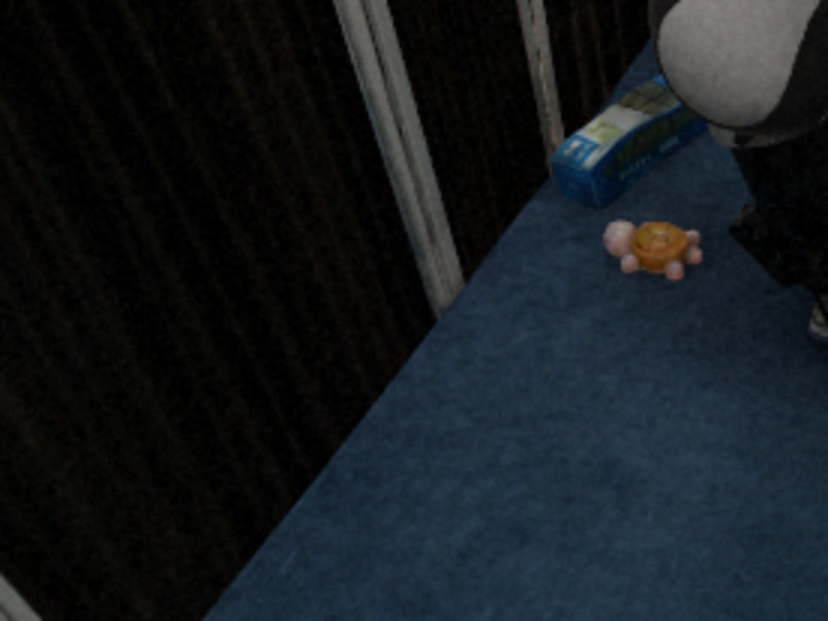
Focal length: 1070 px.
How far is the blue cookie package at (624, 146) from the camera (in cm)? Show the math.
Physical size ~ 6.8 cm
Edges: (600, 114), (645, 173)
Size in the image = sqrt((645 - 600)**2 + (173 - 114)**2) = 74 px
Depth = focal length * physical size / size in the image = 1070 * 6.8 / 74 = 98.3 cm
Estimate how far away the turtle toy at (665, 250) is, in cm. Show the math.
Physical size ~ 8.4 cm
Edges: (603, 239), (701, 257)
Size in the image = sqrt((701 - 603)**2 + (257 - 239)**2) = 100 px
Depth = focal length * physical size / size in the image = 1070 * 8.4 / 100 = 89.9 cm
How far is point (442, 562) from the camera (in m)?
0.704
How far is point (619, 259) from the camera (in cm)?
90.3
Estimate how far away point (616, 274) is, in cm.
88.9
